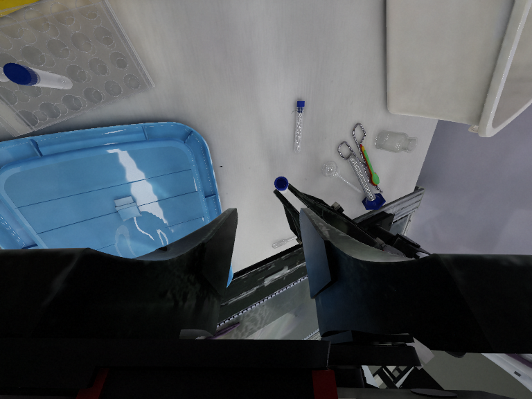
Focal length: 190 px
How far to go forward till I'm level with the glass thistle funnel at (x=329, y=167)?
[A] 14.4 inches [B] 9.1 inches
B
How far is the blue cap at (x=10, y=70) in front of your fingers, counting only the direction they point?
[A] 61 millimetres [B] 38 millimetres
A
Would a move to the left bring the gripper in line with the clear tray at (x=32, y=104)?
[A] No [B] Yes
B
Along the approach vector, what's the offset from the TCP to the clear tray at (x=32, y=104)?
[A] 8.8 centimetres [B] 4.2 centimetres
A
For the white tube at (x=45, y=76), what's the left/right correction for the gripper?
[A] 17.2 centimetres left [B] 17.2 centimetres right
A
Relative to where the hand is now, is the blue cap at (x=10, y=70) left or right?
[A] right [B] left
B
